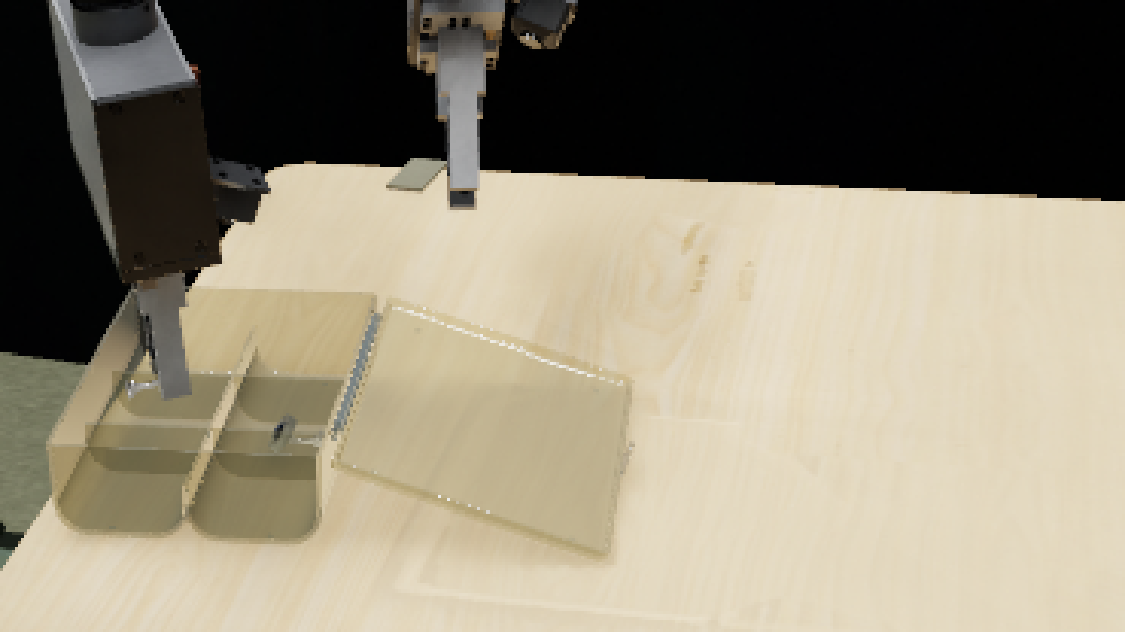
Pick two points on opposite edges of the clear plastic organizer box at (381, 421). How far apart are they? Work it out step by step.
Real size ≈ 25.7 cm
Endpoints: (67, 406), (625, 433)
Size in the image = √((625 - 67)² + (433 - 406)²) = 559 px
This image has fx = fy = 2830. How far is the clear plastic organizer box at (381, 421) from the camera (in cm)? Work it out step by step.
Distance = focal length · real size / size in the image = 2830 · 25.7 / 559 = 130.1 cm
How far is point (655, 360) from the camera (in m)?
1.379
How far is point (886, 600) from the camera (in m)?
1.156
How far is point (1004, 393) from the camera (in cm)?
132.5
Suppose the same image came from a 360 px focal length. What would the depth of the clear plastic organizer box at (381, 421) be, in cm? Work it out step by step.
Distance = focal length · real size / size in the image = 360 · 25.7 / 559 = 16.6 cm
